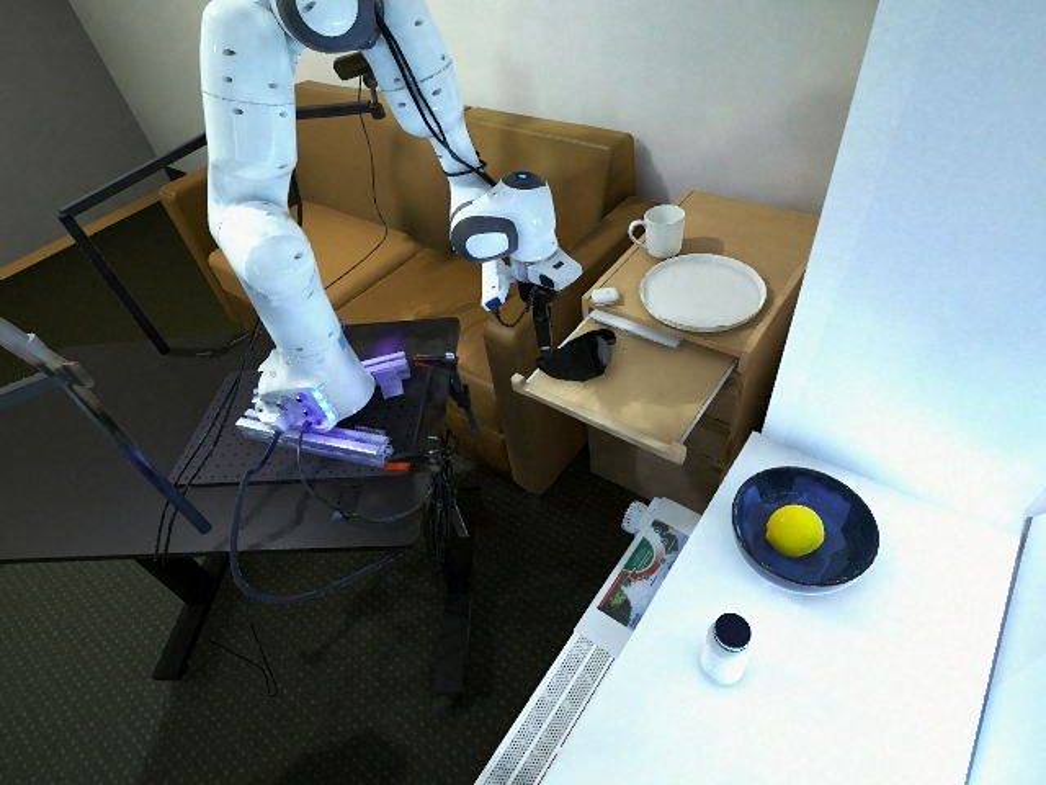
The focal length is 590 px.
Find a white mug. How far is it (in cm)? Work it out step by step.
Location: (657, 226)
Edge pixels: (657, 206), (657, 257)
Apparent size = 257 − 206 = 51 px
Real size ≈ 12.4 cm
Depth = focal length × real size ÷ apparent size = 590 × 12.4 ÷ 51 = 143.5 cm
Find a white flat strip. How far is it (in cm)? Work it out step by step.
Location: (651, 334)
Edge pixels: (590, 312), (678, 343)
Apparent size = √((678 − 590)² + (343 − 312)²) = 93 px
Real size ≈ 21.1 cm
Depth = focal length × real size ÷ apparent size = 590 × 21.1 ÷ 93 = 133.9 cm
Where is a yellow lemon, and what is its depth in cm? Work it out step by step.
Location: (806, 529)
Edge pixels: (795, 505), (795, 557)
Apparent size = 557 − 505 = 52 px
Real size ≈ 6.8 cm
Depth = focal length × real size ÷ apparent size = 590 × 6.8 ÷ 52 = 77.2 cm
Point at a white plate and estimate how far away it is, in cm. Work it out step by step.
Location: (718, 301)
Edge pixels: (640, 292), (766, 292)
Apparent size = 766 − 640 = 126 px
Real size ≈ 26.5 cm
Depth = focal length × real size ÷ apparent size = 590 × 26.5 ÷ 126 = 124.1 cm
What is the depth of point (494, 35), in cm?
173.4
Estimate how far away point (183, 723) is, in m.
1.52
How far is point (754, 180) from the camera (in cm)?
154.4
